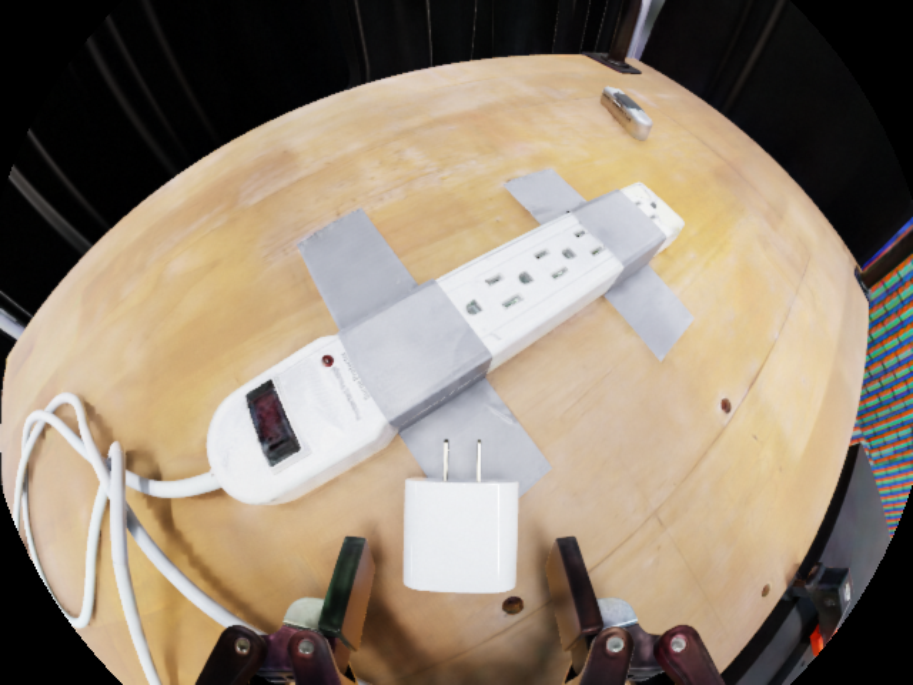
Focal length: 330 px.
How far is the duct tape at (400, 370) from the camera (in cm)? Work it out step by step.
Physical size ≈ 4.7 cm
Edge pixels: (370, 395), (472, 329)
Apparent size = √((472 − 370)² + (395 − 329)²) = 121 px
Depth = focal length × physical size / apparent size = 330 × 4.7 / 121 = 12.8 cm
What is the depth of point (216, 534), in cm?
11.5
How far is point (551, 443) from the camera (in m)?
0.14
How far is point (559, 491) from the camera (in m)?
0.13
